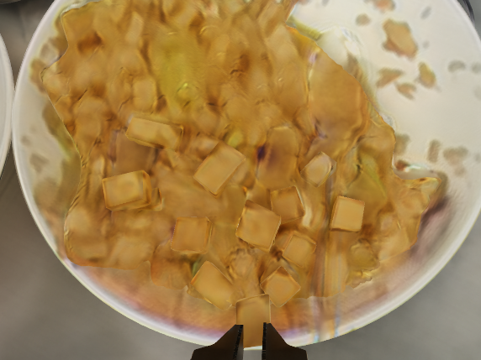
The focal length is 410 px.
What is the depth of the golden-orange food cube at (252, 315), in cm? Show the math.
Physical size ≈ 1.8 cm
Edge pixels: (251, 296), (254, 346)
Size in the image = sqrt((254 - 251)^2 + (346 - 296)^2) = 50 px
Distance from the camera = focal length * physical size / size in the image = 410 * 1.8 / 50 = 14.8 cm
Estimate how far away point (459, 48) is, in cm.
23.8
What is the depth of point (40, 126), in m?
0.221
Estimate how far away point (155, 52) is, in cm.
23.0
